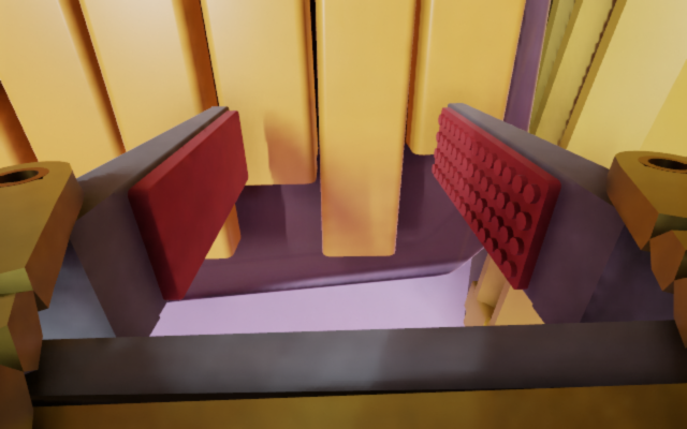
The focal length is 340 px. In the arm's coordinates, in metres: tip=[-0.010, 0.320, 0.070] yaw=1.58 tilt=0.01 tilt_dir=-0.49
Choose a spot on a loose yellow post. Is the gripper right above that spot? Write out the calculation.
Loose yellow post: pixel (352, 77)
Spot straight below the gripper: (338, 125)
Gap right in the picture ≈ 0.004 m
Gap up in the picture ≈ 0.016 m
Picture right, in the arm's axes = (cos(yaw), sin(yaw)) = (cos(1.58), sin(1.58)) = (-0.009, 1.000)
Picture up, in the arm's axes = (-sin(yaw), cos(yaw)) = (-1.000, -0.009)
Move = gap right * picture right + gap up * picture up = 0.004 * (-0.009, 1.000) + 0.016 * (-1.000, -0.009) = (-0.016, 0.004) m
Goal = tip + move = (-0.010, 0.320) + (-0.016, 0.004) = (-0.026, 0.324) m
Distance to move = sqrt((-0.016)^2 + 0.004^2) = 0.016 m
Lined up (within 0.02 m)? 0.016 < 0.02, so yes
